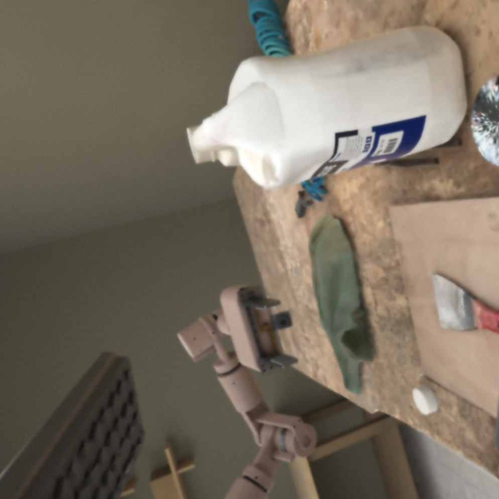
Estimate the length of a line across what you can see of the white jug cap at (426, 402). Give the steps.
Physical size ≈ 4.6 cm
Edges: (419, 386), (430, 412)
Apparent size = √((430 - 419)² + (412 - 386)²) = 28 px
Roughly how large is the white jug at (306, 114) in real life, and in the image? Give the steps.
Physical size ≈ 28.7 cm
Edges: (188, 138), (464, 84)
Apparent size = √((464 - 188)² + (138 - 84)²) = 281 px
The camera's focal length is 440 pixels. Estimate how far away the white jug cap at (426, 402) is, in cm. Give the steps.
Depth = focal length × physical size / apparent size = 440 × 4.6 / 28 = 72.3 cm
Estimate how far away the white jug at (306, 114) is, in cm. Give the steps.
Depth = focal length × physical size / apparent size = 440 × 28.7 / 281 = 44.9 cm
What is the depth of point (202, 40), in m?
1.092
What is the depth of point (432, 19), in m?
0.492
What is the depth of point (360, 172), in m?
0.774
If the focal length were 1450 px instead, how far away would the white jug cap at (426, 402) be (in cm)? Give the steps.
Depth = focal length × physical size / apparent size = 1450 × 4.6 / 28 = 238.2 cm
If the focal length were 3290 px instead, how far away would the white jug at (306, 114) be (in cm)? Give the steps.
Depth = focal length × physical size / apparent size = 3290 × 28.7 / 281 = 336.0 cm
